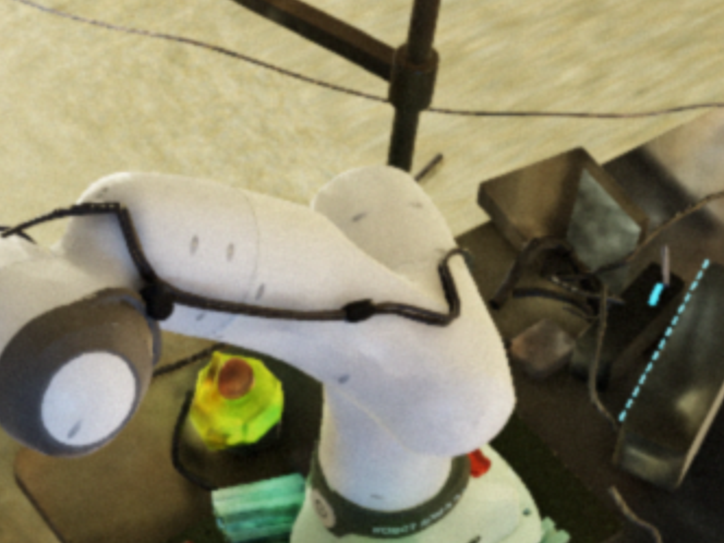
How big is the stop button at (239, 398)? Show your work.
True size ≈ 8.8 cm
Endpoints: (228, 450), (248, 358)
Size in pixels = √((248 − 228)² + (450 − 358)²) = 94 px
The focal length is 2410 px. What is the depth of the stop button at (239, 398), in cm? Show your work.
Depth = focal length × true size / size in pixels = 2410 × 8.8 / 94 = 225.6 cm
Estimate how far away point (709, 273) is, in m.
2.319
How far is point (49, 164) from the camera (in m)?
3.417
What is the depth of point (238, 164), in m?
3.446
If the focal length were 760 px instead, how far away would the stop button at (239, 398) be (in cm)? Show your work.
Depth = focal length × true size / size in pixels = 760 × 8.8 / 94 = 71.1 cm
